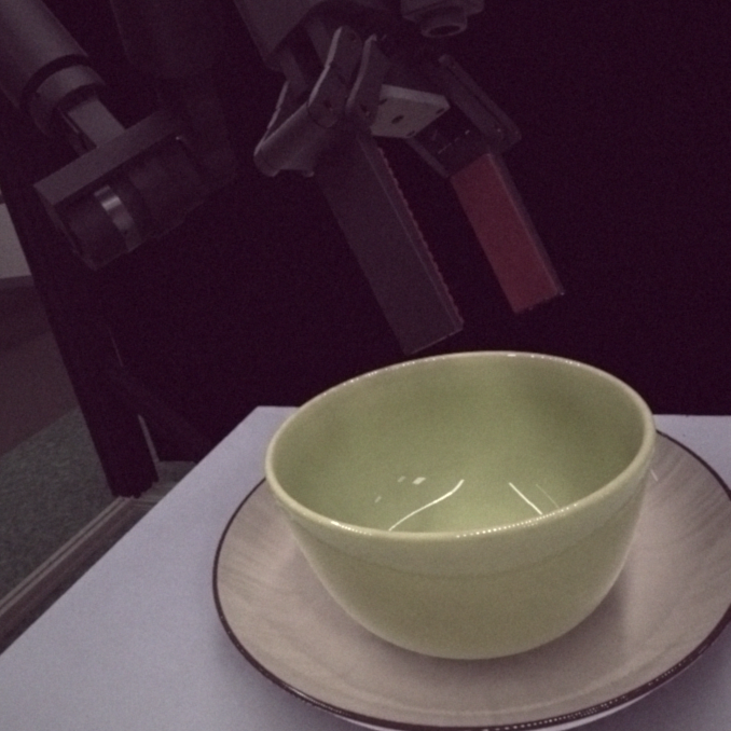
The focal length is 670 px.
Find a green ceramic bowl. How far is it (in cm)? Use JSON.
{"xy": [494, 460], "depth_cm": 27.2}
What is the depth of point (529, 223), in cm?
29.7
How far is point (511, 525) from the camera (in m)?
0.163
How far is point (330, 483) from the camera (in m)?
0.258
